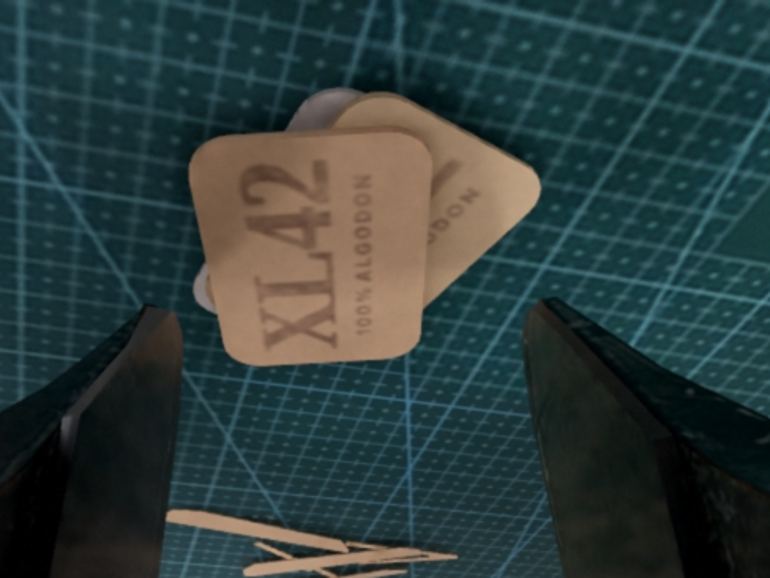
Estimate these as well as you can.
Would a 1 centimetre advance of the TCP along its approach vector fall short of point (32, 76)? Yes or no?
Yes

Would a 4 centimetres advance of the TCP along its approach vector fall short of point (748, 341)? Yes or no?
No

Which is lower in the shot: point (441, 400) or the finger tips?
Point (441, 400)

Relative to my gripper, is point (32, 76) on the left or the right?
Left

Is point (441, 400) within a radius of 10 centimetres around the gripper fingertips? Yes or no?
Yes

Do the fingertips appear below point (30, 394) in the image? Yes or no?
No

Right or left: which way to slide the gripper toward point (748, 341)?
Right

